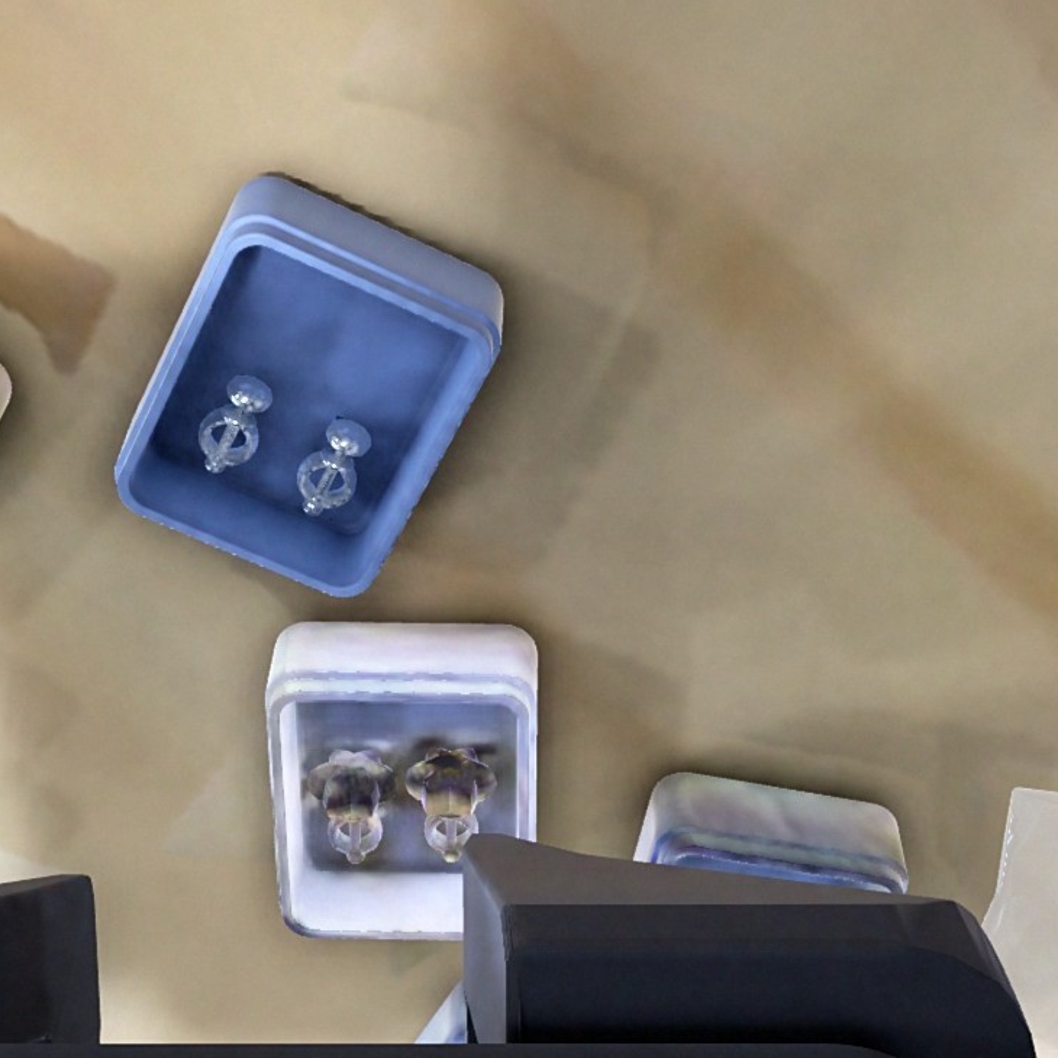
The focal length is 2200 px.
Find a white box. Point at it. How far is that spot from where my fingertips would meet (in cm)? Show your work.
Where the fingertips would meet: at (284, 940), depth: about 16.1 cm
White box: at (360, 729), depth: about 17.5 cm
Forward = object depth - fingertip depth = 17.5 - 16.1 = 1.4 cm
Right of the fingertips: about 0.4 cm
Down from the fingertips: about -1.4 cm
Total distance = sqrt(forward^2 + right^2 + down^2) = sqrt(1.4^2 + 0.4^2 + (-1.4)^2) = 2.0 cm
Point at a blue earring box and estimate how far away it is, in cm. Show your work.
Position in the image: (232, 416)
Edges: (237, 555), (388, 227)
Span in the image = sqrt((388 - 237)^2 + (555 - 227)^2) = 361 px
Physical span: about 2.6 cm
Distance = focal length * physical span / span in the image = 2200 * 2.6 / 361 = 15.8 cm
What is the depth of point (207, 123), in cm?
15.2
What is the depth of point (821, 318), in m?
0.159
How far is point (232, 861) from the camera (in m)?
0.185
